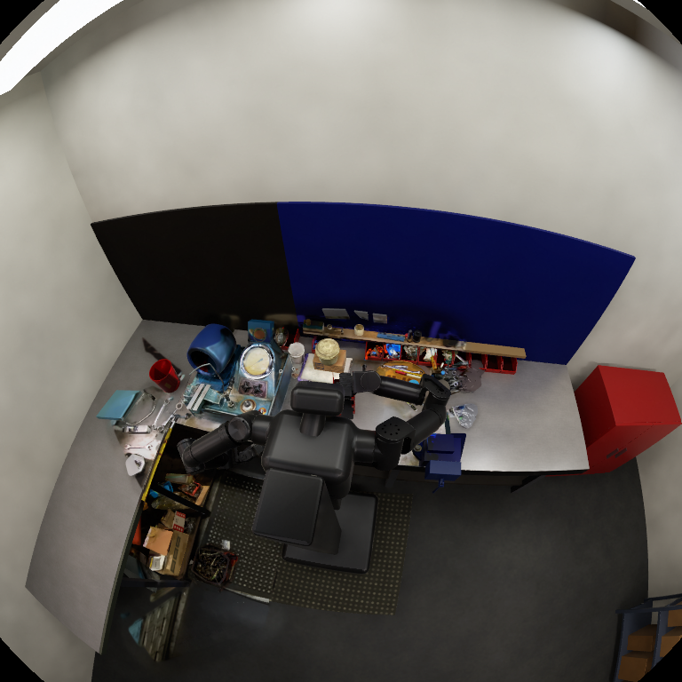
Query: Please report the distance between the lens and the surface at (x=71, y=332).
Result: That's 1.44 meters.
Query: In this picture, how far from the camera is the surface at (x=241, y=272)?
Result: The surface at (x=241, y=272) sits about 1.62 meters away.
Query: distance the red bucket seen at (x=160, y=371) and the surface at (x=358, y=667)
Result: Roughly 2.38 meters.
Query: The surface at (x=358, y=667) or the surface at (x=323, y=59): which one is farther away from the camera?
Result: The more distant is the surface at (x=358, y=667).
